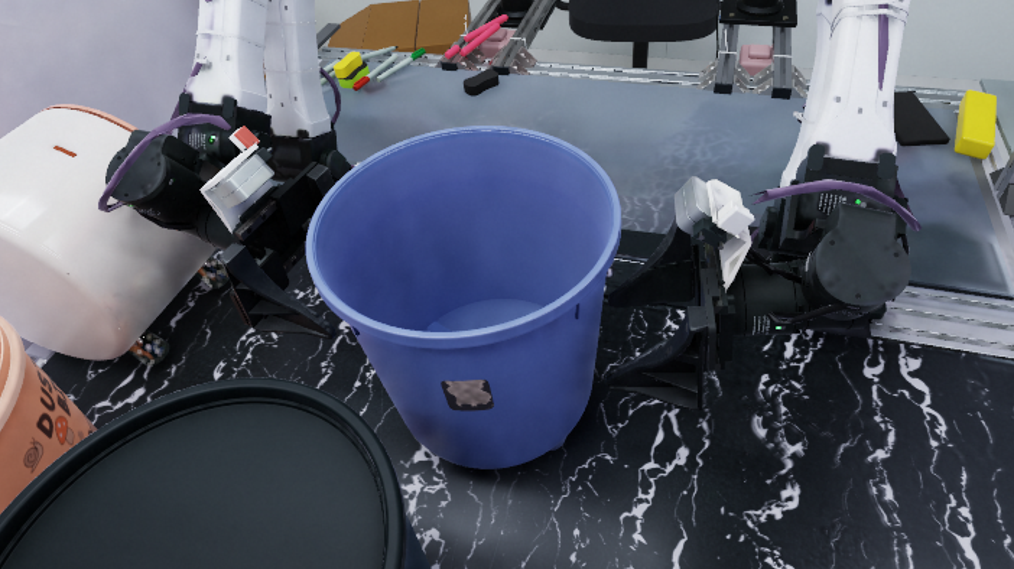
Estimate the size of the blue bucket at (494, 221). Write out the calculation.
Physical size ≈ 30.0 cm
Opposite edges: (423, 446), (484, 125)
Size in pixels = √((484 − 423)² + (446 − 125)²) = 327 px
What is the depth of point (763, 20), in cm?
122.4
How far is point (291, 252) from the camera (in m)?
0.66
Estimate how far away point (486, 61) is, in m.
1.27
